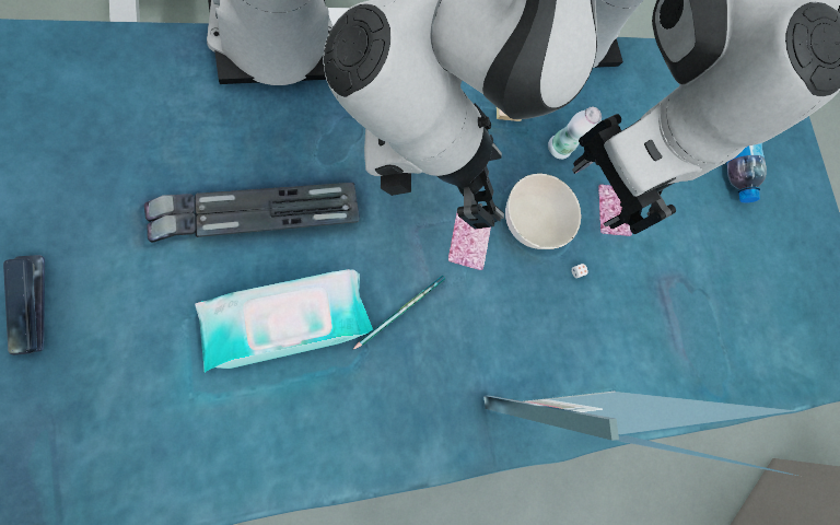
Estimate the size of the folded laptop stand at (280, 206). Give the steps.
Actual size ~ 27.6 cm
Edge pixels: (147, 219), (356, 199)
Size in pixels = sqrt((356 - 147)**2 + (219 - 199)**2) = 210 px
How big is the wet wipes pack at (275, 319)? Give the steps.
Actual size ~ 20.6 cm
Edge pixels: (201, 337), (362, 300)
Size in pixels = sqrt((362 - 201)**2 + (337 - 300)**2) = 165 px
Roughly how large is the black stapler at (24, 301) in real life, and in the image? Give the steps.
Actual size ~ 11.4 cm
Edge pixels: (24, 255), (24, 354)
Size in pixels = 354 - 255 = 99 px
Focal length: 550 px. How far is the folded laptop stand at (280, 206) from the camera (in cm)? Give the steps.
Depth = focal length * actual size / size in pixels = 550 * 27.6 / 210 = 72.3 cm
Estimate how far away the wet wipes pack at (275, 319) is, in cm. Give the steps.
Depth = focal length * actual size / size in pixels = 550 * 20.6 / 165 = 68.7 cm
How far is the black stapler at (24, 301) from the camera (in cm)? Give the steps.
Depth = focal length * actual size / size in pixels = 550 * 11.4 / 99 = 63.3 cm
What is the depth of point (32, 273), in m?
0.656
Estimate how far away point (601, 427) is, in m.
0.502
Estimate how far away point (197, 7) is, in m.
1.590
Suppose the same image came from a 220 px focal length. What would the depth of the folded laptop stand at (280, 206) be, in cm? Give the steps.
Depth = focal length * actual size / size in pixels = 220 * 27.6 / 210 = 28.9 cm
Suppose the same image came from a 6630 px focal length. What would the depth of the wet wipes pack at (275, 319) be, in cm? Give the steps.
Depth = focal length * actual size / size in pixels = 6630 * 20.6 / 165 = 827.7 cm
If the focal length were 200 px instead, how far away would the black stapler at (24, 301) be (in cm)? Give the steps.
Depth = focal length * actual size / size in pixels = 200 * 11.4 / 99 = 23.0 cm
